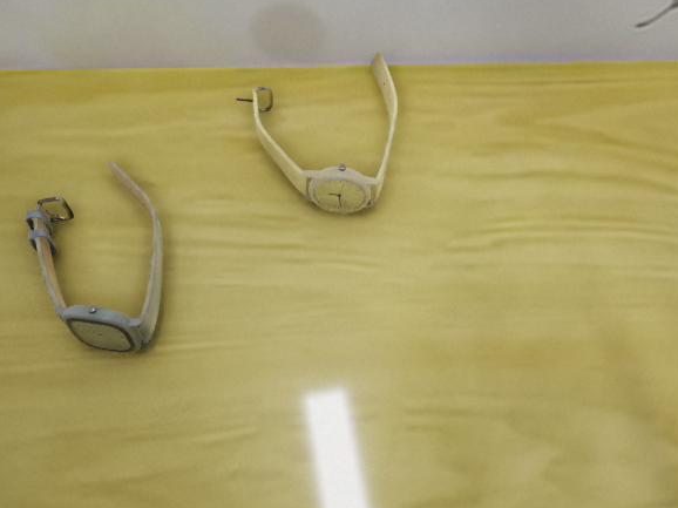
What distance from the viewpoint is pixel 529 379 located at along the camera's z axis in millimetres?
271

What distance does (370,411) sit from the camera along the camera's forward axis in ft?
0.867

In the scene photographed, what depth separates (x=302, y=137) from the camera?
1.091 ft

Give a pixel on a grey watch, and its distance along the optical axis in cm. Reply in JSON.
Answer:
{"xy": [107, 326], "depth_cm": 25.2}

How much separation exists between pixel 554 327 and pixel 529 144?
10.9 centimetres

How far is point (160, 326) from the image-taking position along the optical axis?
0.927 ft

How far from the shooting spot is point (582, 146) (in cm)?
32.9

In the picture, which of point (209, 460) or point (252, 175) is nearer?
point (209, 460)

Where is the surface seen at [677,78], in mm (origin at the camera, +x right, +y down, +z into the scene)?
(203, -106, 352)

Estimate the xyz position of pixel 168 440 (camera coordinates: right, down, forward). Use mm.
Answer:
(-76, 83, 259)

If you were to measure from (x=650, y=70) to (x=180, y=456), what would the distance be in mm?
341

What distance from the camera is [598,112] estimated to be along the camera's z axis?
1.116ft

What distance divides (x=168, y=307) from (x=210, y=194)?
6.7 centimetres

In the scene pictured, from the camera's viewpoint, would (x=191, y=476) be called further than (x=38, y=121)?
No

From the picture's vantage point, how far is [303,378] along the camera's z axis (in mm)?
271

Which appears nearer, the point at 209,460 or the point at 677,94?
the point at 209,460

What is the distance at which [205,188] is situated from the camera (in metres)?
0.318

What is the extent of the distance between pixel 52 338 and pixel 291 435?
0.125 meters

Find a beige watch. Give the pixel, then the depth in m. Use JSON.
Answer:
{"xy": [348, 187], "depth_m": 0.289}
